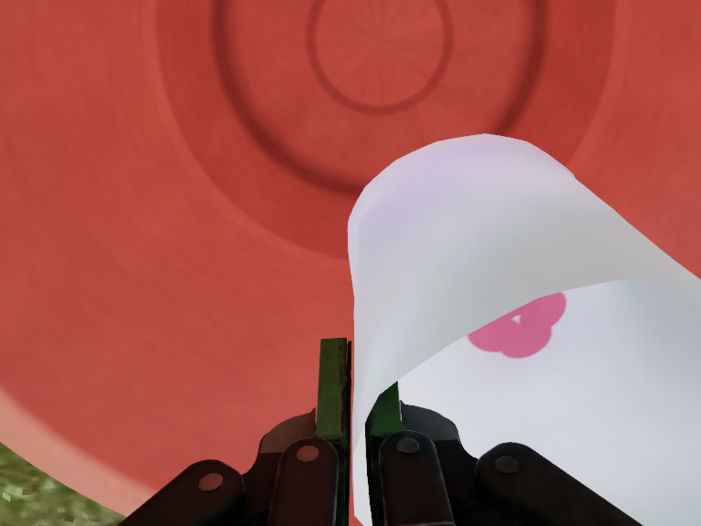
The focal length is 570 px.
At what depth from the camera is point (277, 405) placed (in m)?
0.23

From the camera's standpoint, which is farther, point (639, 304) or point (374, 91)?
point (374, 91)

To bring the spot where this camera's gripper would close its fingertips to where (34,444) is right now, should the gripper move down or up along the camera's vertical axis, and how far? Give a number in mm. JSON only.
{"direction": "down", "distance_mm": 20}

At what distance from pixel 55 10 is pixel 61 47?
12 mm

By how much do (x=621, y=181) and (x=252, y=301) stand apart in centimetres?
17.7

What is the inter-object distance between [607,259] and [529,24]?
28.1cm

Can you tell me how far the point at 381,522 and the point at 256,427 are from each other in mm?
102

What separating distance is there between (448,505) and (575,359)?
120mm

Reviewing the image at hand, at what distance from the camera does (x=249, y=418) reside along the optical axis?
217mm

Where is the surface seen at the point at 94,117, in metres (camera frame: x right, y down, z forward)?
(-0.099, -0.057, 0.224)

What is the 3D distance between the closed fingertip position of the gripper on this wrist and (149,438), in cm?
7.8

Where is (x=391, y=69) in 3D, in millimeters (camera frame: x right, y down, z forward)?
(26, -121, 358)

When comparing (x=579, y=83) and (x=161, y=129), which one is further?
(x=579, y=83)

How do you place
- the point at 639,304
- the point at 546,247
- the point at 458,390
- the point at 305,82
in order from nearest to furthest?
the point at 546,247
the point at 639,304
the point at 458,390
the point at 305,82

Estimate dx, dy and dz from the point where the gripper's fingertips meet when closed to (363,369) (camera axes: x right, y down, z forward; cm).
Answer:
(0.1, -0.5, -2.0)

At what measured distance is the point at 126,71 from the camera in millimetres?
247

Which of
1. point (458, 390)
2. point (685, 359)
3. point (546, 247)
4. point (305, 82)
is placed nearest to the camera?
point (546, 247)

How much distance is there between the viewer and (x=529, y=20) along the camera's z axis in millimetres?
344

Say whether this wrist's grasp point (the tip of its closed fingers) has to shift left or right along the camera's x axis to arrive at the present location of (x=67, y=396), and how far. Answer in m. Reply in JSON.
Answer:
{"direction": "left", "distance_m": 0.088}

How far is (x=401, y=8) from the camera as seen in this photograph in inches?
13.45

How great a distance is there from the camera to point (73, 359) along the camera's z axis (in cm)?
18.4

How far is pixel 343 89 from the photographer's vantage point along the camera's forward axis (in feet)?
1.19

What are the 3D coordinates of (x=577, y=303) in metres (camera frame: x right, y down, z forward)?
(0.090, 0.016, 0.223)

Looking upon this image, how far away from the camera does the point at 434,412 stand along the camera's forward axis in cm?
13.0

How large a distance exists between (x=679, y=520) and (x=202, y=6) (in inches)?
12.56

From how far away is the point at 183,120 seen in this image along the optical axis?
11.68 inches

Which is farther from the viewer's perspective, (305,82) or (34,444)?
(305,82)
